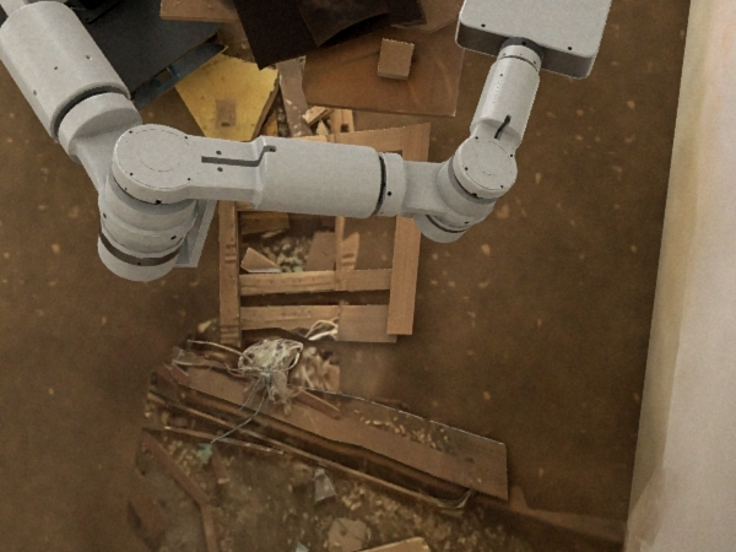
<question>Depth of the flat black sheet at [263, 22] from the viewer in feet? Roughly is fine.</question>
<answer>The flat black sheet at [263, 22] sits about 4 feet away.</answer>
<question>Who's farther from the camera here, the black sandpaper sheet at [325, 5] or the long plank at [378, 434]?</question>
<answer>The long plank is further.</answer>
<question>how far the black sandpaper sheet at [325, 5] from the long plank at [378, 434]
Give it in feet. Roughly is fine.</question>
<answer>The distance is about 4 feet.</answer>
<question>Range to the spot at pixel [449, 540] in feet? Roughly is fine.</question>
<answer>About 7 feet.</answer>
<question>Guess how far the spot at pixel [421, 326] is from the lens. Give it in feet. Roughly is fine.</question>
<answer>The depth is 7 feet.</answer>
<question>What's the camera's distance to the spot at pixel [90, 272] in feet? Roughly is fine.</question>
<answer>Somewhere near 8 feet.</answer>
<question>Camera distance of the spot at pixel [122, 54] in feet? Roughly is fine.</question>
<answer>Somewhere near 7 feet.</answer>
